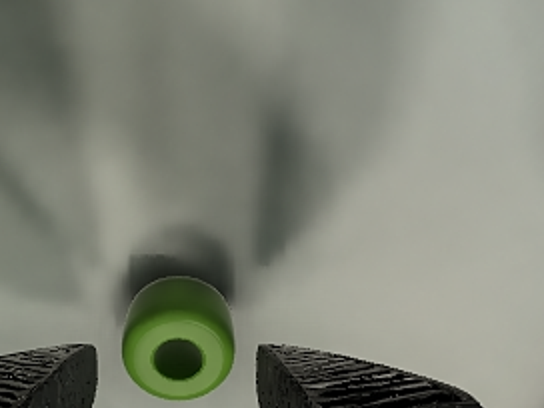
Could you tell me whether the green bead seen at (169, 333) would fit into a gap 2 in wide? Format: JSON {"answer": true}
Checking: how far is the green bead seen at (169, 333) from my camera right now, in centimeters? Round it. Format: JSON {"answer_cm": 14}
